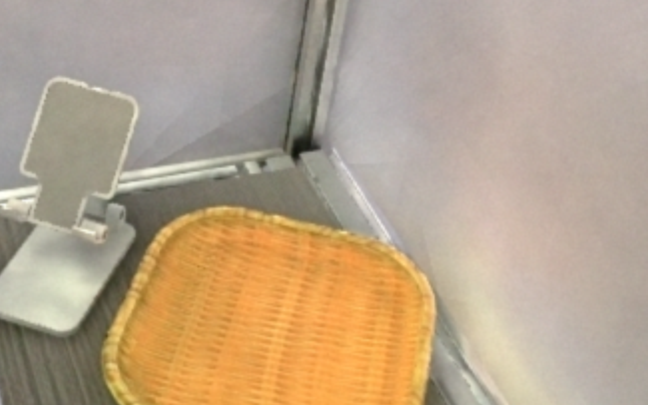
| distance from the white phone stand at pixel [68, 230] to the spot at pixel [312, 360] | 179 mm |
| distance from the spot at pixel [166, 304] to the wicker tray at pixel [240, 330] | 53 mm |
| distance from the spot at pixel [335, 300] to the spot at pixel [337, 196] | 124 mm |
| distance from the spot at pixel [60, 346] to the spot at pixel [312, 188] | 242 mm |
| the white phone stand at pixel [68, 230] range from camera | 659 mm |
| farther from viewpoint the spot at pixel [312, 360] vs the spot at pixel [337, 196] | the spot at pixel [337, 196] |
